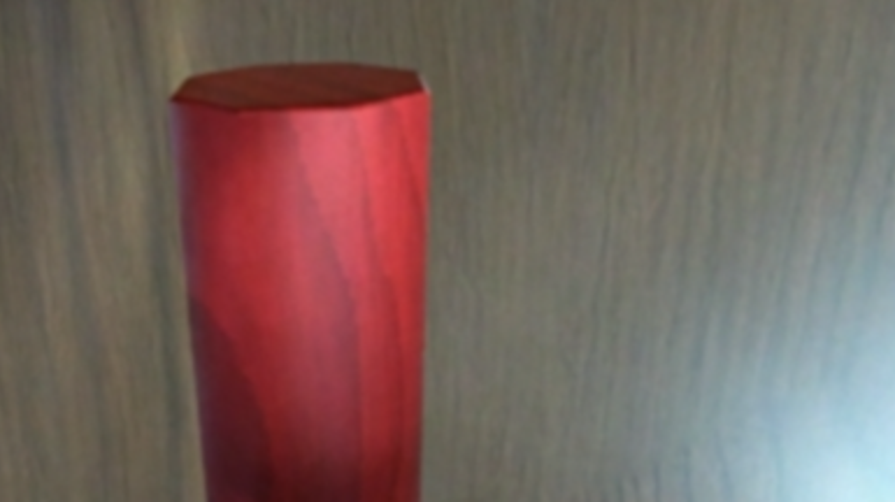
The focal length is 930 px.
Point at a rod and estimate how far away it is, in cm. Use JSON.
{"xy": [319, 375], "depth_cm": 6.0}
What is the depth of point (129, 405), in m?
0.291
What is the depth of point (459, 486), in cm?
27.1
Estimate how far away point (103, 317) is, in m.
0.283
